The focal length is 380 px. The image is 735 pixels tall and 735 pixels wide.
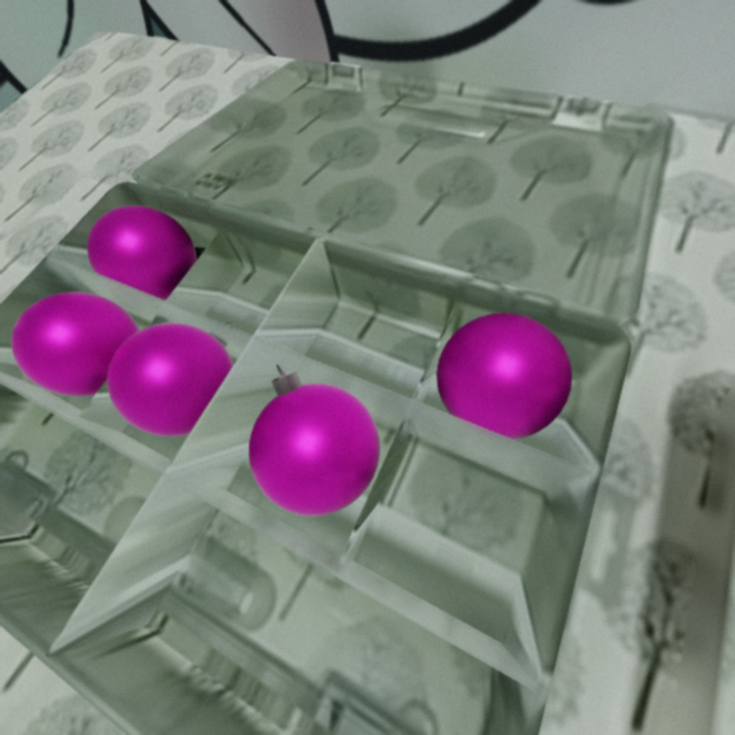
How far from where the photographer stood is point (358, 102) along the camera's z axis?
303 millimetres

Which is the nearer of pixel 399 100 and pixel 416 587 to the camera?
pixel 416 587

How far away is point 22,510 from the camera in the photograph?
0.20 meters

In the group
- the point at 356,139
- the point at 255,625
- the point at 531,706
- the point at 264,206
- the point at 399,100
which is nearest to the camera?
the point at 531,706

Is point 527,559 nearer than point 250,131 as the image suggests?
Yes

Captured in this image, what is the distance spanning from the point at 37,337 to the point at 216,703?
0.17 metres

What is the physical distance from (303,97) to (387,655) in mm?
382

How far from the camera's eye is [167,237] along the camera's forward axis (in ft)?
0.68

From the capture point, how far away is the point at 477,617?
155 mm

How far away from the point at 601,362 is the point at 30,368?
262mm

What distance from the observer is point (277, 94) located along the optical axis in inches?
12.42

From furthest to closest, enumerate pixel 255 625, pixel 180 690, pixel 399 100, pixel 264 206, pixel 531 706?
pixel 399 100 > pixel 264 206 > pixel 255 625 > pixel 180 690 > pixel 531 706

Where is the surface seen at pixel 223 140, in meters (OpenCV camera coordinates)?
(-0.107, -0.168, 0.280)

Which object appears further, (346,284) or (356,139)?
(356,139)

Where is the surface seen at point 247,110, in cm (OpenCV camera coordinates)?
(-9.3, -20.0, 29.4)

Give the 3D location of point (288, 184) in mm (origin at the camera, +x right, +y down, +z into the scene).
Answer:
(-51, -118, 244)

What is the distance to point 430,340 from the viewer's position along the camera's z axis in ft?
0.69

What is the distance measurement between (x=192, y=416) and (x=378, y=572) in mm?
108

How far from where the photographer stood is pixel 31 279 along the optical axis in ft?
0.67

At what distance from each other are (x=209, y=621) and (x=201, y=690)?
0.083ft

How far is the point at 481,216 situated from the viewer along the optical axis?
0.22 metres

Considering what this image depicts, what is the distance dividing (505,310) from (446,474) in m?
0.08

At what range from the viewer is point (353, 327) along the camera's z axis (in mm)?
220
